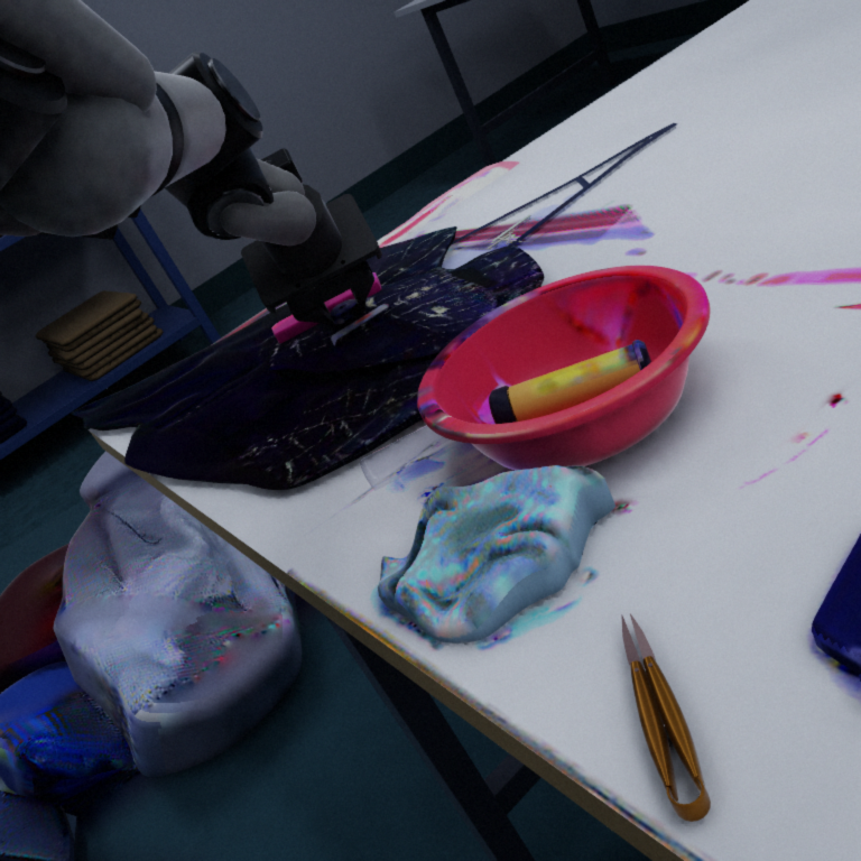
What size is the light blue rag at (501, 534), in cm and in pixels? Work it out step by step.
Real span ≈ 10.8 cm
Edge pixels: (427, 633), (554, 465)
Apparent span = √((554 − 427)² + (633 − 465)²) = 211 px
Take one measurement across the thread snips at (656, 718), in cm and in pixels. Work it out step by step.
Real span ≈ 1.6 cm
Edge pixels: (641, 724), (681, 709)
Apparent span = √((681 − 641)² + (724 − 709)²) = 43 px
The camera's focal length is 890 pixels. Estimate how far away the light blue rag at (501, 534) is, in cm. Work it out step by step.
Depth = focal length × real span / apparent span = 890 × 10.8 / 211 = 45.6 cm
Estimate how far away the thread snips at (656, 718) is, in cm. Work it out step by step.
Depth = focal length × real span / apparent span = 890 × 1.6 / 43 = 33.1 cm
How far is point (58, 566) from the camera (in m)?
2.175
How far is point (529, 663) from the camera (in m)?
0.412
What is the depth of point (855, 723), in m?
0.320
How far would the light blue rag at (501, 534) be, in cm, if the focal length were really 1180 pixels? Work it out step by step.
Depth = focal length × real span / apparent span = 1180 × 10.8 / 211 = 60.4 cm
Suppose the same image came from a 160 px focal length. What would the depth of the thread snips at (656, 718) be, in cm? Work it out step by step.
Depth = focal length × real span / apparent span = 160 × 1.6 / 43 = 6.0 cm
